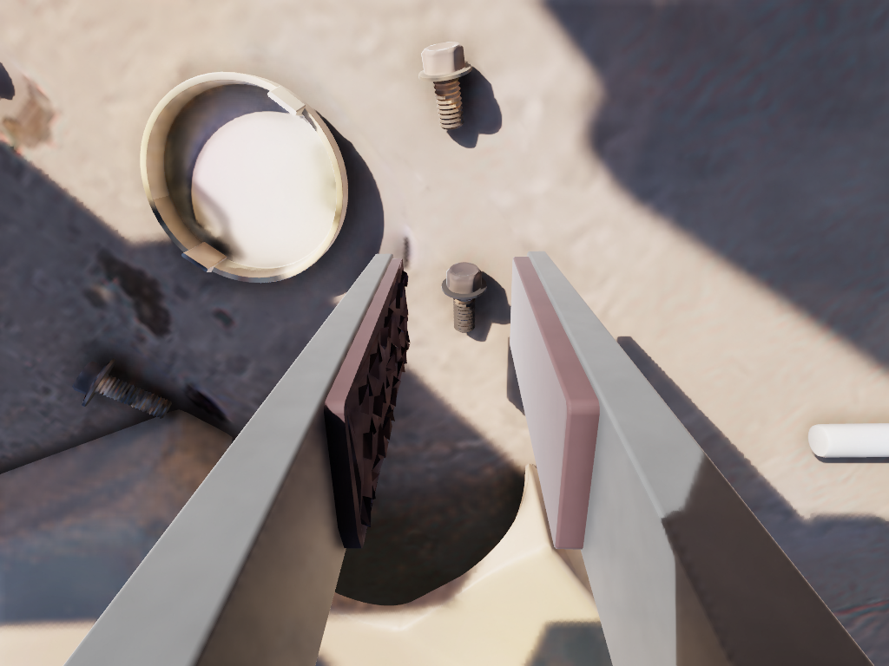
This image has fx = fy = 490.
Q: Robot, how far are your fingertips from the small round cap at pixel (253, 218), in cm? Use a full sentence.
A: From the end effector fingertips to the small round cap at pixel (253, 218) it is 6.1 cm.
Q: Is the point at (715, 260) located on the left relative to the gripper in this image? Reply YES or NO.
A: NO.
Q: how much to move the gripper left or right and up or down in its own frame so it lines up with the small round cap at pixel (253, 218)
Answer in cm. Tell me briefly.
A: The gripper should go 5.2 cm left and 1.1 cm up.
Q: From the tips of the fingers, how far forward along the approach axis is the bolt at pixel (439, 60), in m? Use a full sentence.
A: The remaining forward travel before the fingers are even with the bolt at pixel (439, 60) is 0.021 m.
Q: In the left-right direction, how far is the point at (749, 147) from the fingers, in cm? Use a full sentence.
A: The side offset from the fingertips to the point at (749, 147) works out to 6.7 cm right.
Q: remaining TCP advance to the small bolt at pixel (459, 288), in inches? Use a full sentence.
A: Along the tool axis, the small bolt at pixel (459, 288) sits beyond the tool tip by 0.8 in.
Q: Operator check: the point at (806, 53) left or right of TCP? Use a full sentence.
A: In this image, the point at (806, 53) sits on the gripper's right.
